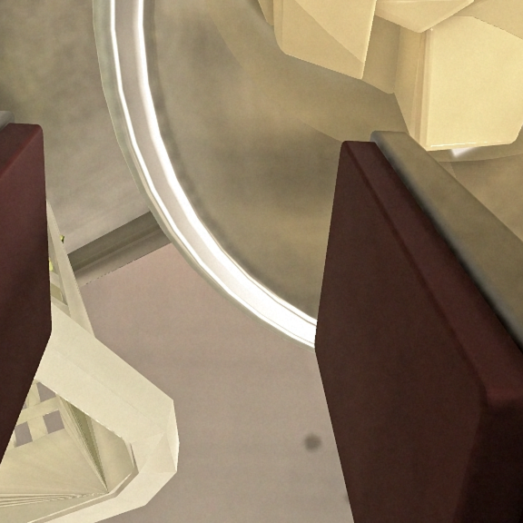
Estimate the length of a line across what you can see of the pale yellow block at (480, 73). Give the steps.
True span ≈ 3.2 cm
Endpoints: (472, 147), (487, 23)
Span in pixels = √((487 - 472)² + (147 - 23)²) = 125 px
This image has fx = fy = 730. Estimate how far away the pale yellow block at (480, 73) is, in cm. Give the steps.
Distance from the camera = focal length × true span / span in pixels = 730 × 3.2 / 125 = 18.7 cm
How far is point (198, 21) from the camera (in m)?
0.156
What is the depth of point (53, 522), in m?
0.209
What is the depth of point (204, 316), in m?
0.524
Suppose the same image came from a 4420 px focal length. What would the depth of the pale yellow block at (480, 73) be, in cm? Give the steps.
Distance from the camera = focal length × true span / span in pixels = 4420 × 3.2 / 125 = 113.2 cm
